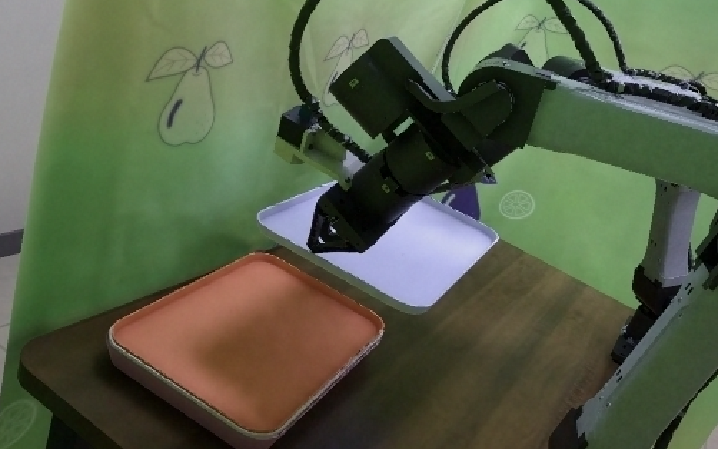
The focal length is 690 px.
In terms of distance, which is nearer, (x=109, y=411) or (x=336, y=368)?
(x=109, y=411)

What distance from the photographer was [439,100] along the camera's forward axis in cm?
54.2

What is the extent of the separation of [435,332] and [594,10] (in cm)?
51.1

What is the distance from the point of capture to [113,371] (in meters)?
0.754

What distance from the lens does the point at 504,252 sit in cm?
145.0

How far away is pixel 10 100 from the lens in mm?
1894

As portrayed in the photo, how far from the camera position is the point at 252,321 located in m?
0.865

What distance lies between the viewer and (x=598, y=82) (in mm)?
541

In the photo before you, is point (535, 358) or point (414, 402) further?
point (535, 358)

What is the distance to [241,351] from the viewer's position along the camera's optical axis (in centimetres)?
80.6

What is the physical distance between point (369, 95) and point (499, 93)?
4.25 inches

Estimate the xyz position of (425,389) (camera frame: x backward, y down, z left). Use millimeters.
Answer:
(-913, 217, -88)

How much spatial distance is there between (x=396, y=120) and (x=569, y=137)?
0.140 metres

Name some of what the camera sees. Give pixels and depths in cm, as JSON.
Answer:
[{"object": "orange tray", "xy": [263, 346], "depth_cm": 82.7}, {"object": "pink tray", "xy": [136, 372], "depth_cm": 73.3}]

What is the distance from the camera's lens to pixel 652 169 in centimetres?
53.7

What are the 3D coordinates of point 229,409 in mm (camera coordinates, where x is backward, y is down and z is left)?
(-717, 190, 133)

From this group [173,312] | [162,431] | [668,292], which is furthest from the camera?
[668,292]

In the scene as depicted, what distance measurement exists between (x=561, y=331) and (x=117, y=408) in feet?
2.548
